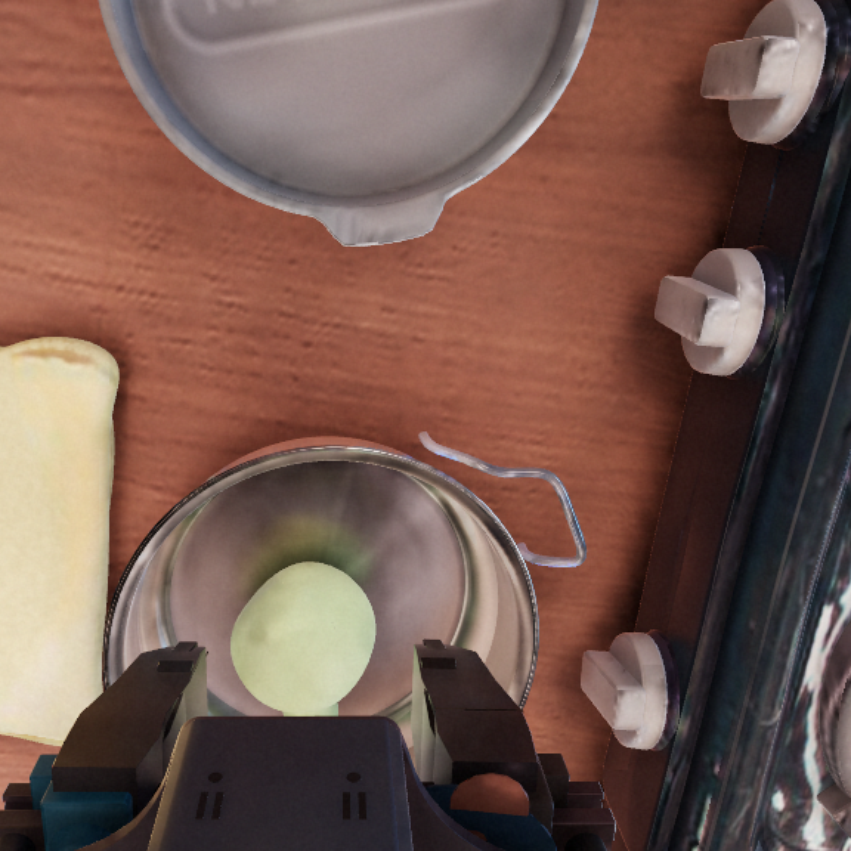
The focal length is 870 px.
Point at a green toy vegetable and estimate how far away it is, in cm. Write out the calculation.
Position in the image: (299, 668)
Edge pixels: (264, 703), (344, 573)
Apparent size = √((344 - 264)² + (703 - 573)²) = 153 px
Real size ≈ 3.5 cm
Depth = focal length · real size / apparent size = 870 · 3.5 / 153 = 19.9 cm
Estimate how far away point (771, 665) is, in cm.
18.1
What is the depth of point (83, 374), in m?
0.198
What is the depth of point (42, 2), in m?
0.186
